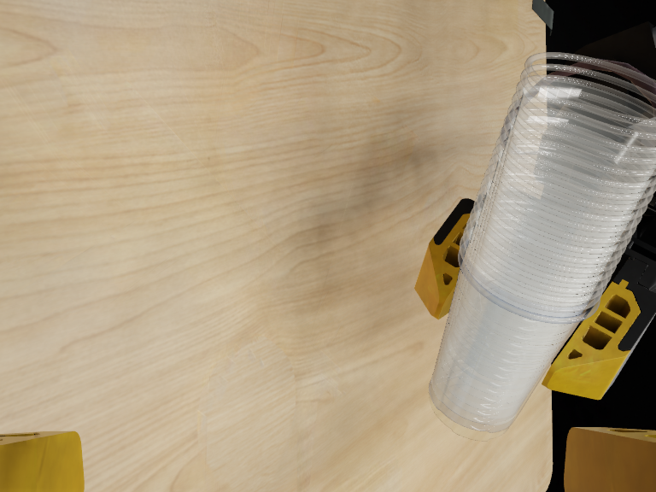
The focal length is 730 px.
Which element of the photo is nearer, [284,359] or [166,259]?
[166,259]

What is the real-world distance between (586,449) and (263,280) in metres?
0.30

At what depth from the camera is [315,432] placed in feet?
1.54

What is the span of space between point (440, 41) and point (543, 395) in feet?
1.36

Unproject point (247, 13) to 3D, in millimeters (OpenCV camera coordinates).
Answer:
(-44, -127, 398)

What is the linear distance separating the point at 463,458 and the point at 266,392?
28.1 cm

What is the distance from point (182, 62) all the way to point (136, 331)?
13.5 cm

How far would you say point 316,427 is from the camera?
0.47m

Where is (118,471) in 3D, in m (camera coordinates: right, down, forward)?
(-0.100, 0.107, 0.348)

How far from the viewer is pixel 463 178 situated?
610 millimetres

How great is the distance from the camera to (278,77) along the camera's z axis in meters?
0.42

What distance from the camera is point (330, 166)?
1.526 feet

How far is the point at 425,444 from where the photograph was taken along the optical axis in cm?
58.6

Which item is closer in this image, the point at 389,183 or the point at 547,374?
the point at 547,374

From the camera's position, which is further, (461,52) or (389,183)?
(461,52)

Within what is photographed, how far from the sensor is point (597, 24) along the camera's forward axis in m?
1.52

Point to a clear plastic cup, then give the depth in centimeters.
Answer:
[468,407], 36.8 centimeters

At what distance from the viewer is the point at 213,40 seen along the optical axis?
0.38 meters
